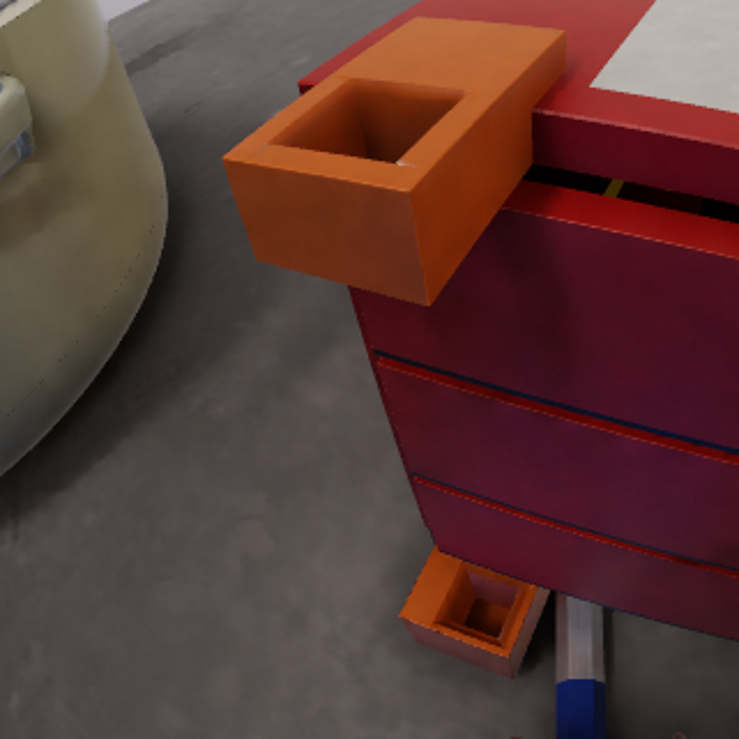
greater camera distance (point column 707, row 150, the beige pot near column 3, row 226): beige pot near column 3, row 226
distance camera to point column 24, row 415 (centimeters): 19.8
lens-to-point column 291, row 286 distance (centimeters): 26.3
